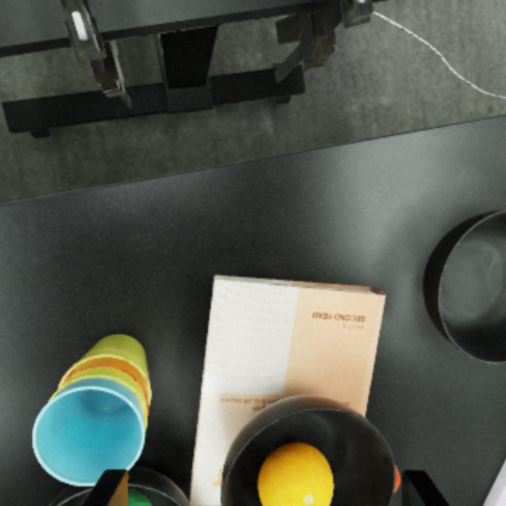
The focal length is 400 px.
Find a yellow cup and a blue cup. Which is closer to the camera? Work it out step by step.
Yellow cup: pixel (90, 373), depth ≈ 31.2 cm
Blue cup: pixel (104, 411), depth ≈ 37.4 cm
Compare the depths: 31.2 < 37.4
Answer: yellow cup
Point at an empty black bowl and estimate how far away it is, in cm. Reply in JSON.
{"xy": [471, 284], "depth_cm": 49.0}
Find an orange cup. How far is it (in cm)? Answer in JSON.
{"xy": [111, 364], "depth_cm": 33.3}
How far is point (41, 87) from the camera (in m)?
1.025
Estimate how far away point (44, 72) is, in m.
1.021
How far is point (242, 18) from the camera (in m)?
0.363
